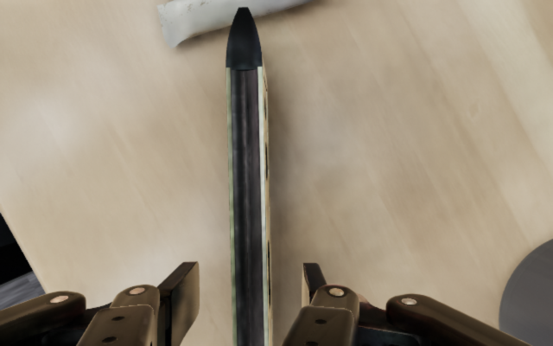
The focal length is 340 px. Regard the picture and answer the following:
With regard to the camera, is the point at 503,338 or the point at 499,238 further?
the point at 499,238

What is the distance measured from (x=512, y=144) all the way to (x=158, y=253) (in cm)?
19.1

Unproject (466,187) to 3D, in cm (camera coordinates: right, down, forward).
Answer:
(9.7, 0.7, 17.2)

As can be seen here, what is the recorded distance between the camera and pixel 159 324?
0.323 feet

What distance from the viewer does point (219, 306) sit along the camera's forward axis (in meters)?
0.18

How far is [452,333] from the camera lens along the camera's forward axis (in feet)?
0.24

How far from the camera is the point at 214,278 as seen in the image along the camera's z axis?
0.18 metres

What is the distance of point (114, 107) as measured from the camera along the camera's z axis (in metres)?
0.17

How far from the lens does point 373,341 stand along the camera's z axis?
87 mm

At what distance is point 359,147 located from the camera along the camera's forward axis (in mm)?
173

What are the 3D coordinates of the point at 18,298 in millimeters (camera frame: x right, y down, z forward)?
(-892, 435, 1160)

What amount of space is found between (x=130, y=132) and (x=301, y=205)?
96 mm

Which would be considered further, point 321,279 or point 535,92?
point 535,92

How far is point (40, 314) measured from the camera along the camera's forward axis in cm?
8.1

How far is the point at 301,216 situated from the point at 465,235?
8.5 centimetres

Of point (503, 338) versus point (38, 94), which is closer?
point (503, 338)

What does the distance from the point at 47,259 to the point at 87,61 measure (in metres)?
0.11

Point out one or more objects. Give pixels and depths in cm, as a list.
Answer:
- long black rod (251, 214): 13.3 cm
